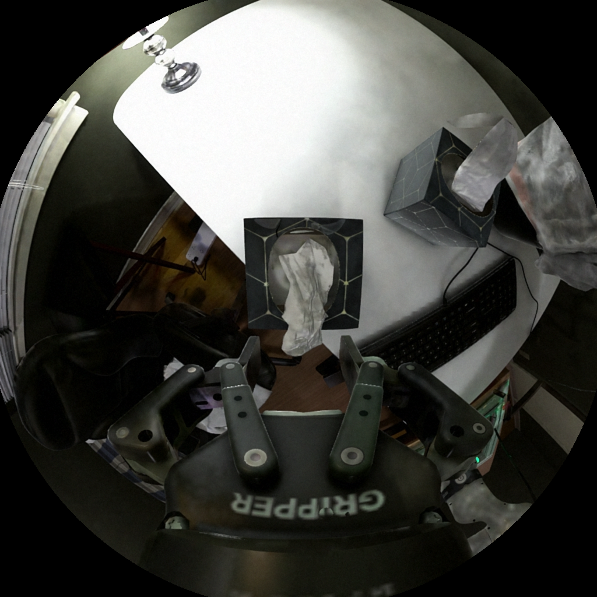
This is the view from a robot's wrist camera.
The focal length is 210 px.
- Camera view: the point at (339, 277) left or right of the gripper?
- right
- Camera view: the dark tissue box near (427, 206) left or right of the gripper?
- right
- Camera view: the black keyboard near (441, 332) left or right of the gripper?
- right
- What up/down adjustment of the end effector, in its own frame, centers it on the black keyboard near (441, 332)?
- 0.072 m down
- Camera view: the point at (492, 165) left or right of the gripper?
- right
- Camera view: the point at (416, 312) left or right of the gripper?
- right
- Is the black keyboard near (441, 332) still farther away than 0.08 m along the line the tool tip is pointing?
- yes
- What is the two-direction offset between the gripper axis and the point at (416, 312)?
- 0.210 m right and 0.041 m down
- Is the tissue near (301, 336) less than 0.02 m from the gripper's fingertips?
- no
